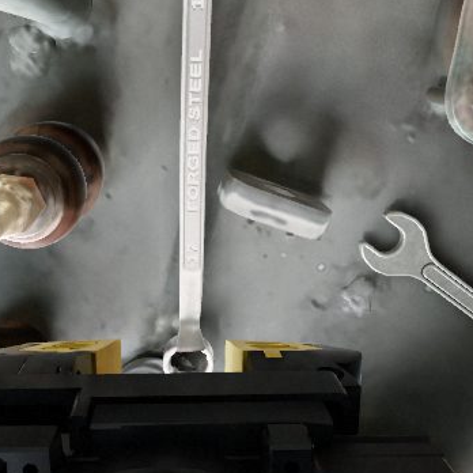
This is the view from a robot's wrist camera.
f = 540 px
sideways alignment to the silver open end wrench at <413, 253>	12.7 centimeters to the right.
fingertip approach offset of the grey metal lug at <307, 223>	7.4 centimeters.
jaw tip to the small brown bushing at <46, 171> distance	8.7 centimeters.
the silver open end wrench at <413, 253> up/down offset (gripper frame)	1.1 centimeters up.
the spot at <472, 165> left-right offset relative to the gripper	15.5 centimeters to the right.
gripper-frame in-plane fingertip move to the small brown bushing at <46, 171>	5.0 centimeters to the left; 6.1 centimeters up.
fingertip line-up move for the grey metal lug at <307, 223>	6.2 centimeters to the right; 3.4 centimeters up.
